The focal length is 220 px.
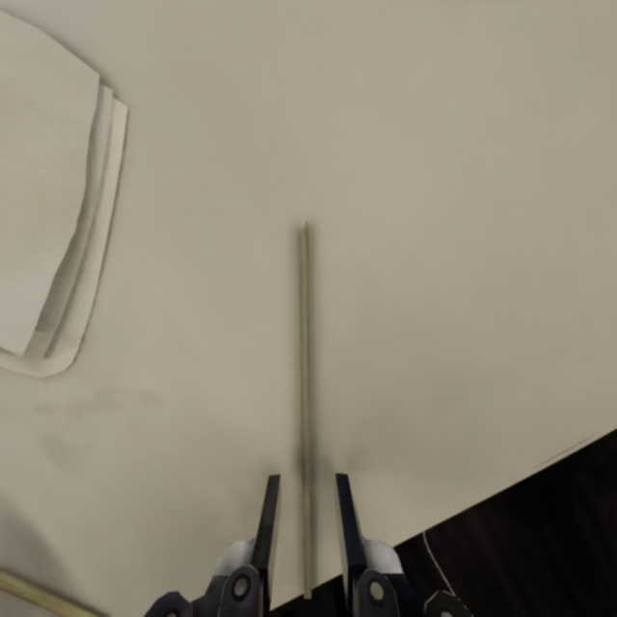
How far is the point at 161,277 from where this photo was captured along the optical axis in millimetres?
112

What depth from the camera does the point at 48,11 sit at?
0.098m

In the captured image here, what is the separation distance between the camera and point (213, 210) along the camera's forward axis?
0.108 metres

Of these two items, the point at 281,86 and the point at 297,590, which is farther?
the point at 297,590

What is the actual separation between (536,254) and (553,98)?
72 mm

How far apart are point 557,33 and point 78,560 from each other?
1.260 feet

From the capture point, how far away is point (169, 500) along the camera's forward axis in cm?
12.9

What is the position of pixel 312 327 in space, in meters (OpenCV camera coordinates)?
(0.002, 0.010, 0.116)

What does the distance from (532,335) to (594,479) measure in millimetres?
1622

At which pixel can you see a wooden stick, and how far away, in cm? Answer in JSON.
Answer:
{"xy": [19, 585], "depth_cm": 13.2}

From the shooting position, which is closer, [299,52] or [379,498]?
[299,52]

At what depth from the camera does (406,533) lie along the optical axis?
0.131 meters

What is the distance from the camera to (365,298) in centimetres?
11.4

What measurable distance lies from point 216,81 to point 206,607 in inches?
7.95

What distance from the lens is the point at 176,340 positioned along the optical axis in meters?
0.117

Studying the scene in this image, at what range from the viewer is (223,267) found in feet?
0.367

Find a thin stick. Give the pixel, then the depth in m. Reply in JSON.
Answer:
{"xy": [302, 268], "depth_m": 0.107}

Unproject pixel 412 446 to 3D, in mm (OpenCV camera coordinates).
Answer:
(60, 80, 124)
